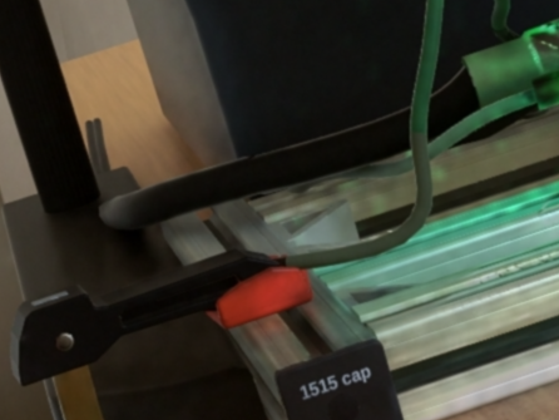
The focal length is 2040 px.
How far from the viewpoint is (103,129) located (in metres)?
1.378

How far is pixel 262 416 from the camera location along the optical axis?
0.746 metres

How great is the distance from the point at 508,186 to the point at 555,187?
10.9cm

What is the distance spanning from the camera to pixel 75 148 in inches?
42.23

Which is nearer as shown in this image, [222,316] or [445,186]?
[222,316]

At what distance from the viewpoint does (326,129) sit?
38.03 inches

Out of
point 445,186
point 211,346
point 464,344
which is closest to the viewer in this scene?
point 464,344

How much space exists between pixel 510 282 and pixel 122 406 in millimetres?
155

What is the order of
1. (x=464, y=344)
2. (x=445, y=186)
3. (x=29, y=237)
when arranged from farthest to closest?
1. (x=29, y=237)
2. (x=445, y=186)
3. (x=464, y=344)

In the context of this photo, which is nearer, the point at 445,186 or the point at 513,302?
the point at 513,302

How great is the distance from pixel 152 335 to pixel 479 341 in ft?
0.531

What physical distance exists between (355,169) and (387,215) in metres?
0.050

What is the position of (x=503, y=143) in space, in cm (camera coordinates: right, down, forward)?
(9.8, -2.9, 90.0)

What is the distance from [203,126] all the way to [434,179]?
218mm

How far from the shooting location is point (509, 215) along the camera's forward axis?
0.788 m

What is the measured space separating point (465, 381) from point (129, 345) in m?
0.168

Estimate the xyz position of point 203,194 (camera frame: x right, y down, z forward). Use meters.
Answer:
(-0.033, -0.006, 0.878)

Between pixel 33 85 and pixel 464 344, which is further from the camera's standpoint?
pixel 33 85

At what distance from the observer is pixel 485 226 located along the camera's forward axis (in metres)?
0.782

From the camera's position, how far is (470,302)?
0.698 meters

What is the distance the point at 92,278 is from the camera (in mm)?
929

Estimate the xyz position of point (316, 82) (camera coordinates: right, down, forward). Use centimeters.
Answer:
(1.7, -6.0, 96.0)

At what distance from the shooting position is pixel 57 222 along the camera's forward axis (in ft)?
3.464
